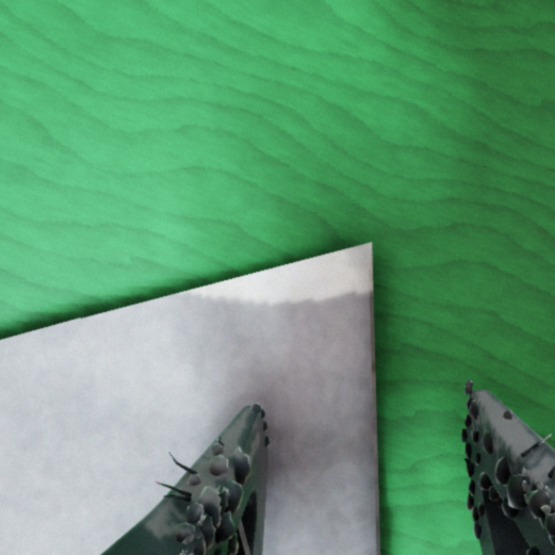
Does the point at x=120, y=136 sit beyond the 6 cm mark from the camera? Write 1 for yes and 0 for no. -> 1
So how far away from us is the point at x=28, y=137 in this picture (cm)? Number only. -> 11.8
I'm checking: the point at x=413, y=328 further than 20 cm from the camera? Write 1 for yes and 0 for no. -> 0
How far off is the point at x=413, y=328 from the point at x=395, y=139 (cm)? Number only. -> 4.3
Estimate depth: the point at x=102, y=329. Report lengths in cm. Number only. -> 11.2
